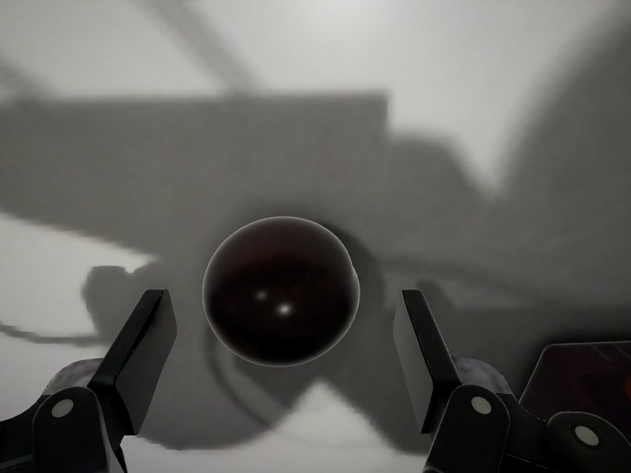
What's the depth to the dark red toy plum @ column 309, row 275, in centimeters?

10 centimetres

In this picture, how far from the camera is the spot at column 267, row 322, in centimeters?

10 centimetres

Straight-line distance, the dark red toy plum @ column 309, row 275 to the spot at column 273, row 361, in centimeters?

3 centimetres

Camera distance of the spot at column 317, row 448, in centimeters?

23 centimetres

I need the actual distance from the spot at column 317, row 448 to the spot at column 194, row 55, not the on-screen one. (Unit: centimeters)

23 centimetres

